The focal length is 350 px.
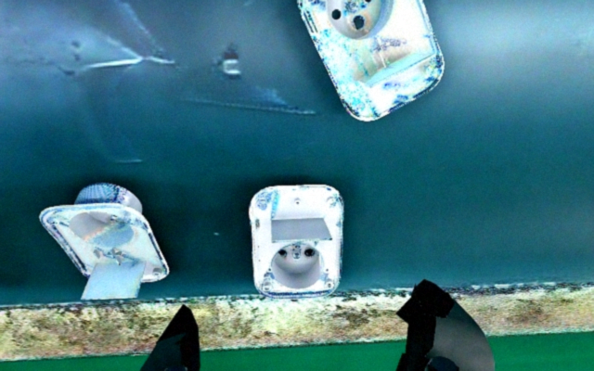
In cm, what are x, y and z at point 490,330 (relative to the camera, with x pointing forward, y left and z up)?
(28.1, -15.4, -11.5)

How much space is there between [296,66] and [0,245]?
22.2 cm

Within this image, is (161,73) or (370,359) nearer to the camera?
(161,73)

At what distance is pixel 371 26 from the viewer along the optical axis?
0.636ft

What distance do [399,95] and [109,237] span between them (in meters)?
0.193

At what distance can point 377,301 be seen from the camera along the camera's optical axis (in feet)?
0.864

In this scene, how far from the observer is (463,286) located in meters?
0.267

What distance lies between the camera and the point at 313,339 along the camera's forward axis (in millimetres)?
273

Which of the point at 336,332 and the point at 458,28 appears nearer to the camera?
the point at 458,28

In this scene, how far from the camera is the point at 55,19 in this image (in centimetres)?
18.6

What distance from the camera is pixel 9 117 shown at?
202 millimetres

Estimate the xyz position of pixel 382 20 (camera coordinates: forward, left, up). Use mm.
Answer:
(185, -45, 86)

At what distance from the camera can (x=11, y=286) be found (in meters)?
0.242

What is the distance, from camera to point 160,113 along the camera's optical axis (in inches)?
8.13

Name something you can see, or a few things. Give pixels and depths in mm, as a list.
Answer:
- white plastic housing [308, 228]: 202 mm

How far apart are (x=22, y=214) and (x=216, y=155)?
130mm

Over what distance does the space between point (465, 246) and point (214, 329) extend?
7.60 inches
